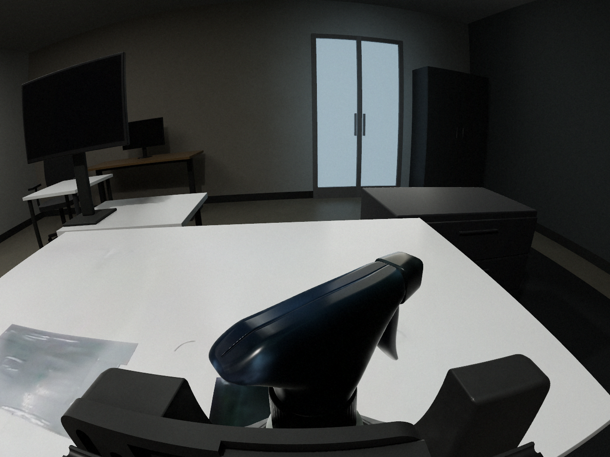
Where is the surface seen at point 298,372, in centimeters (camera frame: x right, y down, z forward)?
(-0.2, 3.7, 7.2)

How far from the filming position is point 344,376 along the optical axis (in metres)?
0.08

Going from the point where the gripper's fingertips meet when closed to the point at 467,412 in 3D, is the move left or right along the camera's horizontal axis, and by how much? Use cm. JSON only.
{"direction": "right", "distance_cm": 2.4}

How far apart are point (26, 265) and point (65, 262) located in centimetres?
15.5

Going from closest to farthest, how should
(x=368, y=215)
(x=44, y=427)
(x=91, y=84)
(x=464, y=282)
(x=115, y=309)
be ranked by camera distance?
1. (x=44, y=427)
2. (x=115, y=309)
3. (x=464, y=282)
4. (x=91, y=84)
5. (x=368, y=215)

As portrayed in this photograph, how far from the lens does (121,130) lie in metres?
0.87

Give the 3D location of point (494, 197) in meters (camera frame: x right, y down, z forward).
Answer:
(1.044, -0.169, 1.432)

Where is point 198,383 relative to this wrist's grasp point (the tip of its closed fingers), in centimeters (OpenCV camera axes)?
(-13.9, 9.4, 19.4)

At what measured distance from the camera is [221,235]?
80.7 cm

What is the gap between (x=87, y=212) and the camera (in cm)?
98.5

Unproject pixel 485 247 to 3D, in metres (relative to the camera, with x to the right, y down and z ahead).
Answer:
(0.836, 0.089, 1.226)

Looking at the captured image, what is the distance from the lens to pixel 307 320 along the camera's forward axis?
0.08 meters

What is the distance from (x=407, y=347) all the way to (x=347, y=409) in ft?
1.15

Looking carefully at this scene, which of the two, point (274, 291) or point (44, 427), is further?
point (274, 291)

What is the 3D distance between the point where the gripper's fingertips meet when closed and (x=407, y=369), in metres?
0.26

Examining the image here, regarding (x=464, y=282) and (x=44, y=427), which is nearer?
(x=44, y=427)

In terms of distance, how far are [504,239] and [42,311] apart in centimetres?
168.3

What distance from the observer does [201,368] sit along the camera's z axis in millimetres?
357

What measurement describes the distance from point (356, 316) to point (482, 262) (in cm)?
143.6

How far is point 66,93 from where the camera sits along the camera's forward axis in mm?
782

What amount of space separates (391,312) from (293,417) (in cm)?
4.7

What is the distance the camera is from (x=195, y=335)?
0.42 metres

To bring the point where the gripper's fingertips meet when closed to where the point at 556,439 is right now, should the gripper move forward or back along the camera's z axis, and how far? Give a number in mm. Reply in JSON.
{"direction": "forward", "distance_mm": 60}

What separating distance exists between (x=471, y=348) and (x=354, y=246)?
15.67 inches

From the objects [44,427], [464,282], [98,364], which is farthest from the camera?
[464,282]

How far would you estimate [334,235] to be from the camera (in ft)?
2.61

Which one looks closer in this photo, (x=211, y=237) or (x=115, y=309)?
(x=115, y=309)
